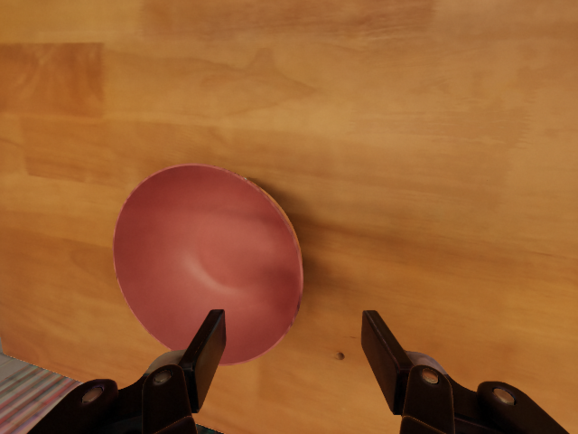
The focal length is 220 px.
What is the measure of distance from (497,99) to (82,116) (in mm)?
410

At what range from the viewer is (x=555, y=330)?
0.188m

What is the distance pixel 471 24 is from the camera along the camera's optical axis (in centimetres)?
16.8

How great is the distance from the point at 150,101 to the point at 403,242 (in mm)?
293

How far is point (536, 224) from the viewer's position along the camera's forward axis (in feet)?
0.587

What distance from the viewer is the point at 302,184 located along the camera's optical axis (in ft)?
0.704

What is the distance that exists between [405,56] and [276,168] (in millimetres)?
140

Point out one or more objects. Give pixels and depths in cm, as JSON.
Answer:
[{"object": "pink bowl", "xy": [230, 246], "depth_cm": 23.9}]

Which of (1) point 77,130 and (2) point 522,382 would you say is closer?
(2) point 522,382

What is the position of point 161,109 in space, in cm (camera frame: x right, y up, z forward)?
(-13.5, 11.3, 23.4)

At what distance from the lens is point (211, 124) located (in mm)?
224

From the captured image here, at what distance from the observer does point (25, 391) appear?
0.529 meters

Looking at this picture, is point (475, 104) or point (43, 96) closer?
point (475, 104)

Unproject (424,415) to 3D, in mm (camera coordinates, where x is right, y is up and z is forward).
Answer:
(37, -54, 61)

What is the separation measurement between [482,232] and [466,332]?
0.094 metres

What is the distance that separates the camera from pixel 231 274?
0.244 metres

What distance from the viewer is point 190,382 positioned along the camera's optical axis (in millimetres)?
81

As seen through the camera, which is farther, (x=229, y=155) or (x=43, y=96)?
(x=43, y=96)
